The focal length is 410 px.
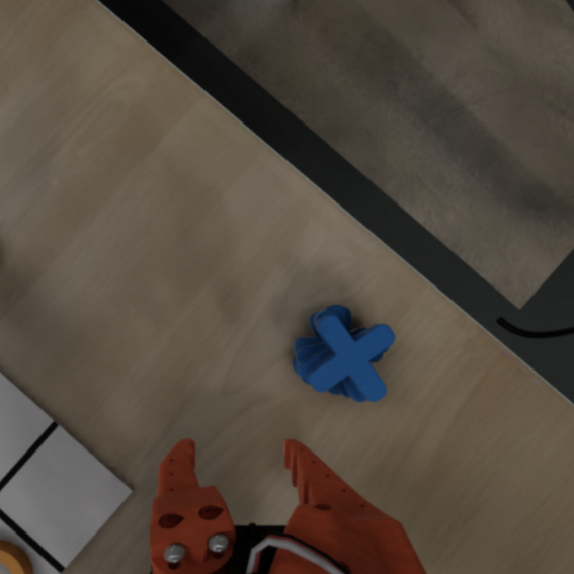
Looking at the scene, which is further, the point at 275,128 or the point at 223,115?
the point at 275,128

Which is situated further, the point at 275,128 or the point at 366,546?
the point at 275,128

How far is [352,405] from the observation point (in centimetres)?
24.7

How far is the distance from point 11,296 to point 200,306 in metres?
0.113

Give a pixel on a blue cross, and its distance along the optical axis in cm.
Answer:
(361, 372), 20.3 cm

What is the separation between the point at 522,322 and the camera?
104.6cm

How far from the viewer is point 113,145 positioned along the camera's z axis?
239 mm

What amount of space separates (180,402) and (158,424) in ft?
0.060

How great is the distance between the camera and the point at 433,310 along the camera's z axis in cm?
25.4

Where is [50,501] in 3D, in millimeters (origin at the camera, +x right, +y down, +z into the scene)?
(-137, 123, 223)

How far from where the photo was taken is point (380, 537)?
10.8 centimetres

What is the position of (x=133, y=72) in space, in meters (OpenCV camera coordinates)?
(-0.094, -0.131, 0.242)

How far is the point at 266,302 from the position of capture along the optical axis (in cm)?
24.4

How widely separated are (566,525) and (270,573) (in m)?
0.252

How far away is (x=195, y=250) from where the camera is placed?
24.1 cm

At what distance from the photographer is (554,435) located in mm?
258

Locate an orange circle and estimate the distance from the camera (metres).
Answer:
(21,569), 0.212 metres

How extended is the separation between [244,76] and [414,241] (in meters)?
0.582

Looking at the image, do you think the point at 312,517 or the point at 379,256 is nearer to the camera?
the point at 312,517
